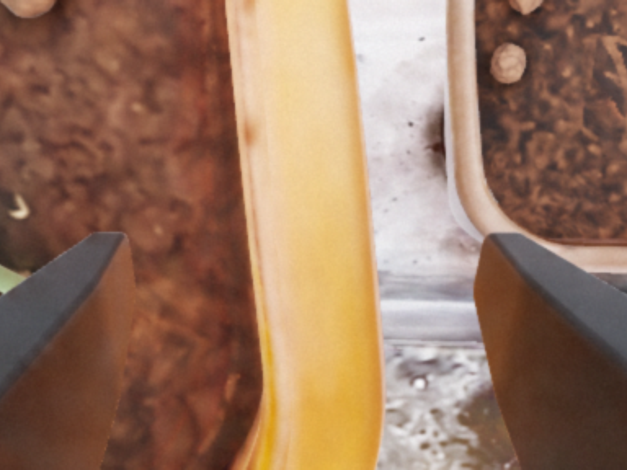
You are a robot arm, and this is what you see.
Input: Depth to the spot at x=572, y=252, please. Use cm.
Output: 31.1 cm.
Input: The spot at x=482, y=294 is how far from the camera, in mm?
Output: 84 mm.
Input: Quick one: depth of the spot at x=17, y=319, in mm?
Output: 59 mm.
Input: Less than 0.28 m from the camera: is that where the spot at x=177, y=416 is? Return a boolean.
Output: True
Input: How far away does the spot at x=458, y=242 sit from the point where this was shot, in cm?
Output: 51.4 cm.
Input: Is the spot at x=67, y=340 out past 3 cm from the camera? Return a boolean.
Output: True
